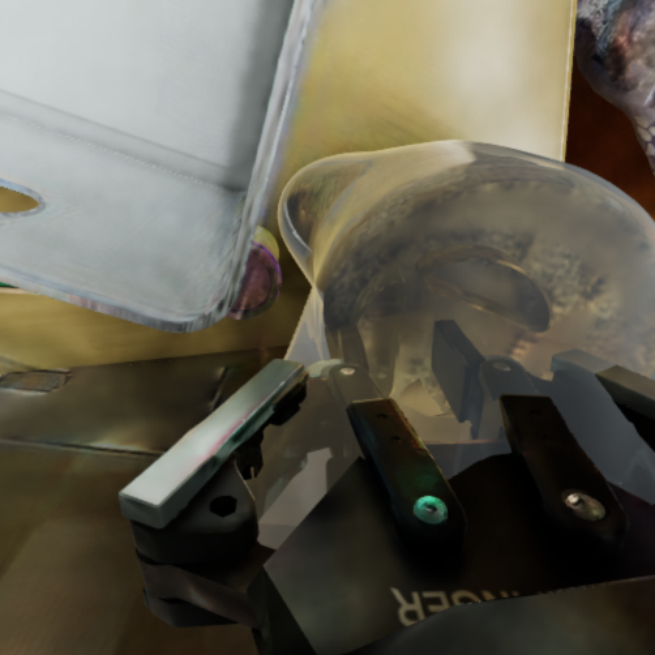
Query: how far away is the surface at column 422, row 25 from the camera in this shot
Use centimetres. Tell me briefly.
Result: The range from the camera to the surface at column 422, row 25 is 24.6 cm.
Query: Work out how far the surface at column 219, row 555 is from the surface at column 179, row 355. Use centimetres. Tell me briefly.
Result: Straight-line distance, the surface at column 219, row 555 to the surface at column 179, row 355: 28.9 cm.
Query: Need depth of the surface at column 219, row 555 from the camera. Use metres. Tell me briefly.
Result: Measured from the camera, the surface at column 219, row 555 is 0.077 m away.
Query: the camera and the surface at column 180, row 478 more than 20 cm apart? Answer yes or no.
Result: No
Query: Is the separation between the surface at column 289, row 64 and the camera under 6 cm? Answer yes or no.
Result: No
